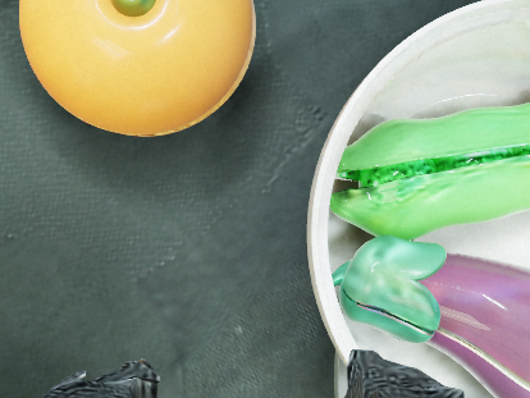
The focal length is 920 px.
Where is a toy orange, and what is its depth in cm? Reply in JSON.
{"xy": [103, 36], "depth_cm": 21.3}
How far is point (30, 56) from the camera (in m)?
0.228
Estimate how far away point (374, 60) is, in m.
0.274
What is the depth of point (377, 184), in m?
0.245
